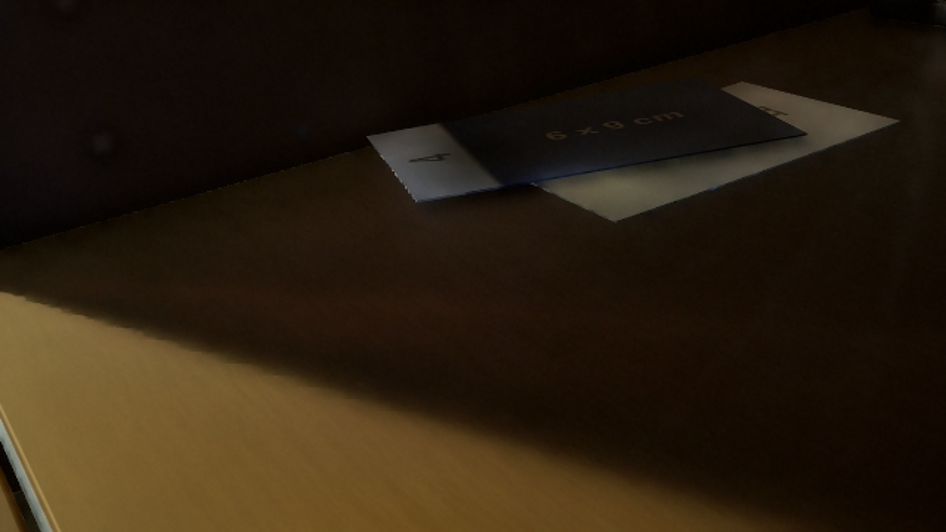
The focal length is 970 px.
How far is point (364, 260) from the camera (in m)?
0.196
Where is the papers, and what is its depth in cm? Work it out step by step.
Pixel: (574, 142)
Edge pixels: (390, 168), (753, 105)
Span in pixels = √((753 - 390)² + (168 - 105)²) = 368 px
Actual span ≈ 9.8 cm
Depth = focal length · actual span / span in pixels = 970 · 9.8 / 368 = 25.8 cm
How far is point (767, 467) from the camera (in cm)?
12.7
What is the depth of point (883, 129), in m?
0.242
